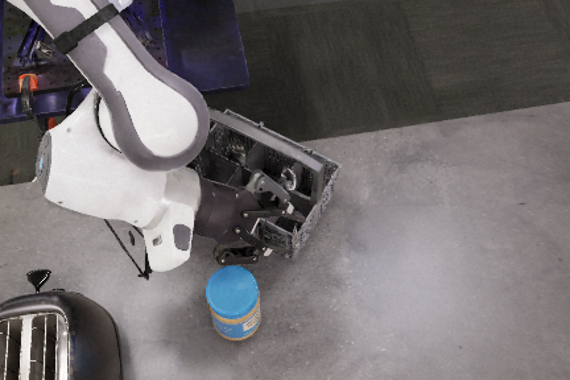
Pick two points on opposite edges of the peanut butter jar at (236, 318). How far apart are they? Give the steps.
Real size: about 7.0 cm
Opposite edges: (213, 323), (261, 313)
Apparent size = sqrt((261 - 213)^2 + (323 - 313)^2) = 49 px
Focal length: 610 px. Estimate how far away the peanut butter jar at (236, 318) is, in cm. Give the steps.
Depth = focal length * real size / apparent size = 610 * 7.0 / 49 = 87.1 cm
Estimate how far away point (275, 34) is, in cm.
253.0
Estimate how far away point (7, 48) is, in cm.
118.1
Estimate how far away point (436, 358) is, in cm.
94.7
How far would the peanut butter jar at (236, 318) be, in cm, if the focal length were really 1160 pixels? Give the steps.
Depth = focal length * real size / apparent size = 1160 * 7.0 / 49 = 165.7 cm
